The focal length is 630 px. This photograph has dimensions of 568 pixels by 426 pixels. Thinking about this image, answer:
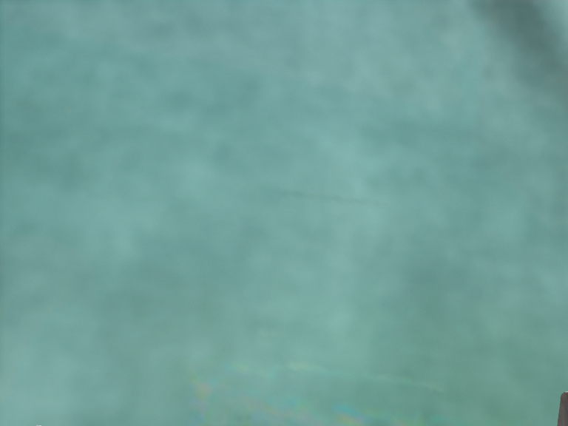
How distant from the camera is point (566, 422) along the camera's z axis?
107 millimetres

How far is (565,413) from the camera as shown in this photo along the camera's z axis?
0.351 feet

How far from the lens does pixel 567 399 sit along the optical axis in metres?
0.106

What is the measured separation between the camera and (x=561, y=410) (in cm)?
10.8
